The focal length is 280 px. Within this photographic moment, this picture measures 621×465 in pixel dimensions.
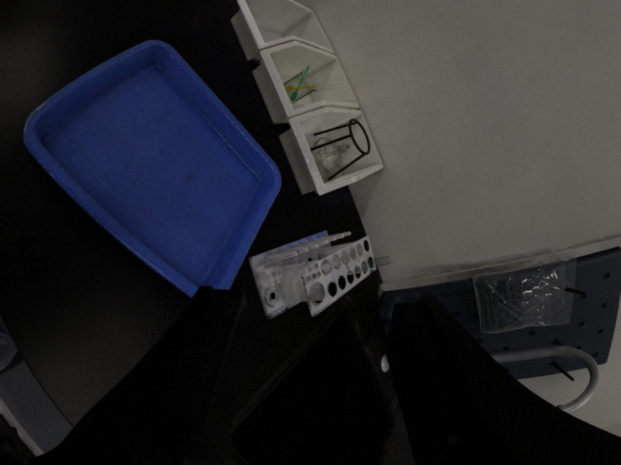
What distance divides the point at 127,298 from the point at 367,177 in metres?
0.61

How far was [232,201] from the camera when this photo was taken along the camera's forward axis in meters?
0.43

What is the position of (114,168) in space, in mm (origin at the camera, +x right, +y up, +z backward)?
(-246, 81, -284)

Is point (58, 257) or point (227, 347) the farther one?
point (58, 257)

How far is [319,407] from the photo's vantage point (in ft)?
2.85

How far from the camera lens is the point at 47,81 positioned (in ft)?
0.68

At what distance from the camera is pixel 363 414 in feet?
2.54

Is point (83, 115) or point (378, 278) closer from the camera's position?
point (83, 115)

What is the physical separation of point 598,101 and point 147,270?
0.90m

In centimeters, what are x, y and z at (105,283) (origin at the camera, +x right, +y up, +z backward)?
(-23.6, -5.8, -25.6)

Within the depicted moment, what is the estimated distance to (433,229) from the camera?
2.182 ft

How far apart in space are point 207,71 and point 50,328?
47.3cm

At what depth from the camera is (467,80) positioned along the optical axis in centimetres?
48.8

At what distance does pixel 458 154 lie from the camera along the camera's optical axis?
566 mm

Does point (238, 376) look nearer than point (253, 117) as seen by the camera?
Yes

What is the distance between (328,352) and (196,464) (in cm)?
51.1

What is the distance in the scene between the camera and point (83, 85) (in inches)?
8.91

